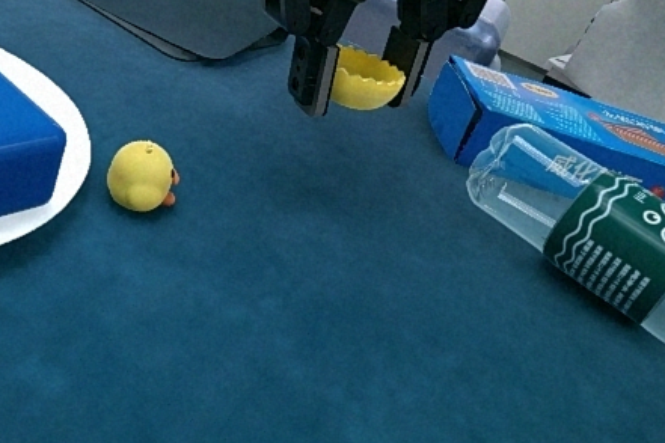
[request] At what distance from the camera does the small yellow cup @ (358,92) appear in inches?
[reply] 13
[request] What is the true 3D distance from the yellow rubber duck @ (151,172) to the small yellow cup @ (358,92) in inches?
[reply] 4
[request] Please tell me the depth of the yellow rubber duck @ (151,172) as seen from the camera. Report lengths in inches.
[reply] 13
